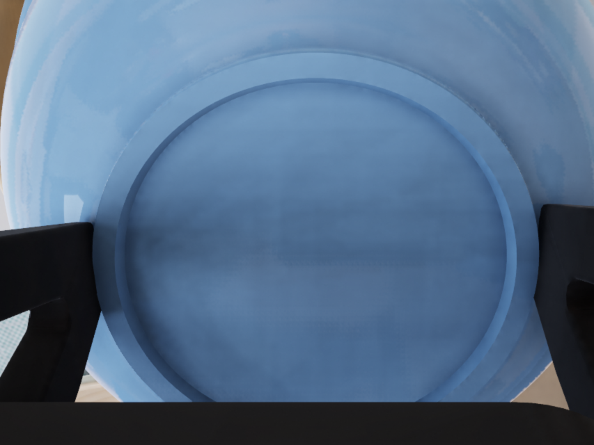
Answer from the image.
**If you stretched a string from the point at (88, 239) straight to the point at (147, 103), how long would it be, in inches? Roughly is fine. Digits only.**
1

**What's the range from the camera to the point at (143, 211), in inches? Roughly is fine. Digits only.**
4

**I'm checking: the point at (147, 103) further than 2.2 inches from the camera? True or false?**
True.

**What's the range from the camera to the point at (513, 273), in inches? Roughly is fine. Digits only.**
4

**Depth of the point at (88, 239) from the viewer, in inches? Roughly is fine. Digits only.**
4

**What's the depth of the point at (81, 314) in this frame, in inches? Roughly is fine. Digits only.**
4

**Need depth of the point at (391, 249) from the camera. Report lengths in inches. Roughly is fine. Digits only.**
4

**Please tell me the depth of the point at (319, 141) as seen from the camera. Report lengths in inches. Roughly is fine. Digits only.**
4

